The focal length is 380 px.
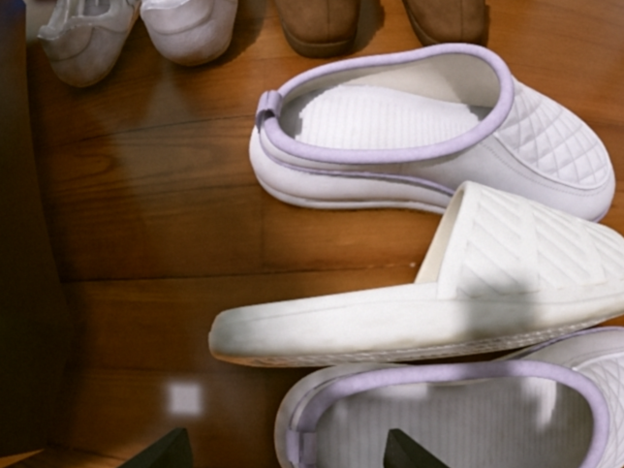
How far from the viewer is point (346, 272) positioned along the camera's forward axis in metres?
0.249

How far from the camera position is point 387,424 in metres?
0.176

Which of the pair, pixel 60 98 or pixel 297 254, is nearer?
pixel 297 254

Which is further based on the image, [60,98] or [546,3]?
[546,3]

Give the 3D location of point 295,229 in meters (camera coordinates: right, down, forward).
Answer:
(-0.012, -0.003, 0.260)

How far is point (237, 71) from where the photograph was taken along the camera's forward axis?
1.029 ft

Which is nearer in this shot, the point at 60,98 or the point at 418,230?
the point at 418,230

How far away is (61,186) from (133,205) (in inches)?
3.34

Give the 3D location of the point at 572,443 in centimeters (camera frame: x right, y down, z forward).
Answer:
(17.2, 13.4, 17.7)

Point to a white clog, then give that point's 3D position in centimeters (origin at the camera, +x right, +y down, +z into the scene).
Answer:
[400,103], at (6.1, -8.9, 24.1)

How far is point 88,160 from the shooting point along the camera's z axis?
0.287 metres

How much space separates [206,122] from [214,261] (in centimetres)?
12.1

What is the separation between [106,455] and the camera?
0.204 meters

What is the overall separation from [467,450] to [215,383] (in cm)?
16.0

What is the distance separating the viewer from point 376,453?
0.172m

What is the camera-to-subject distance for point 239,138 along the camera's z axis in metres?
0.287

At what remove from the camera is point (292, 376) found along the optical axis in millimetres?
226

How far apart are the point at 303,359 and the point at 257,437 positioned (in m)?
0.082

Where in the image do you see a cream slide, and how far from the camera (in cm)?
(485, 248), 15.2 cm
